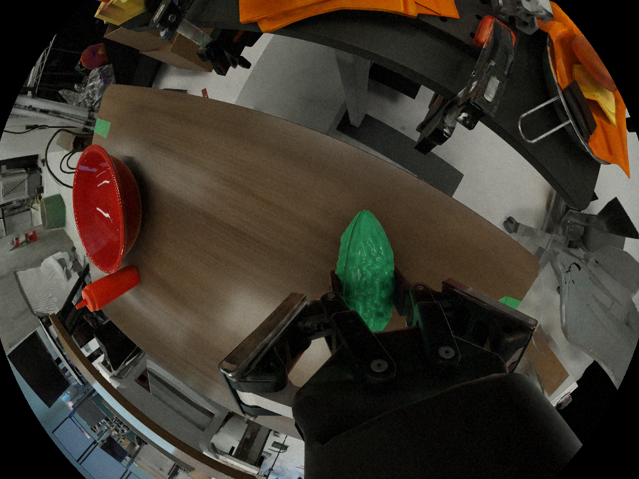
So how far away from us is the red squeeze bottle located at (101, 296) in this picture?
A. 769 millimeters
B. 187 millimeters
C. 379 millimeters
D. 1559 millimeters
B
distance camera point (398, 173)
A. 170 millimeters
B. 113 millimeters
A
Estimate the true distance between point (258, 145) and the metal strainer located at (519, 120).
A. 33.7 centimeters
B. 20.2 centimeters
B
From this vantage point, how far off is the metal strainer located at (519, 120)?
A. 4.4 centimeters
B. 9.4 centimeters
B
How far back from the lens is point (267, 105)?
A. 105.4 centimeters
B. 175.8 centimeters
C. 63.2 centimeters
C
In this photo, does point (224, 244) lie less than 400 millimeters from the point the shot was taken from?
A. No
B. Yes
B
